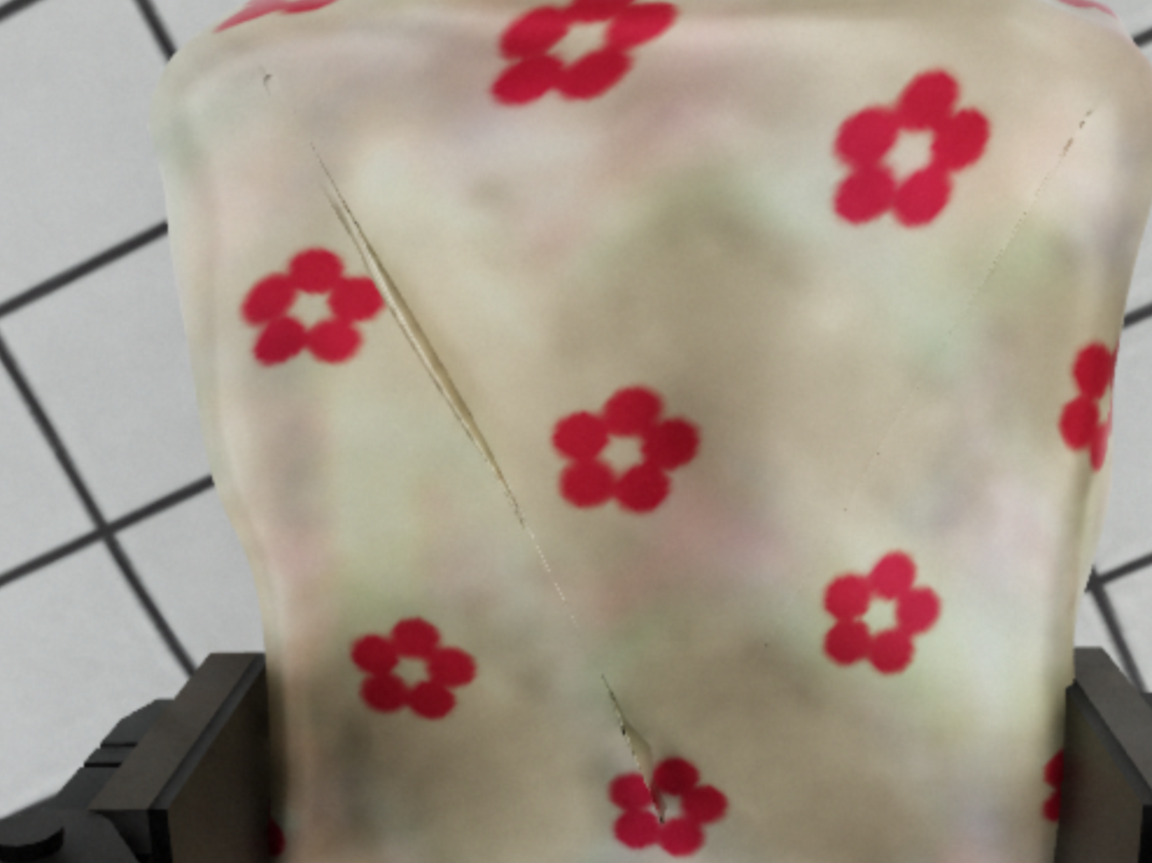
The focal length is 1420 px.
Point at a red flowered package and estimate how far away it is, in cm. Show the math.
Location: (721, 614)
Edges: (209, 471), (1112, 471)
Apparent size = 1112 - 209 = 903 px
Real size: about 8.5 cm
Depth = focal length * real size / apparent size = 1420 * 8.5 / 903 = 13.4 cm
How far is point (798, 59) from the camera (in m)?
0.12
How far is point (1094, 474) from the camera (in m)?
0.13
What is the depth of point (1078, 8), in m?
0.13
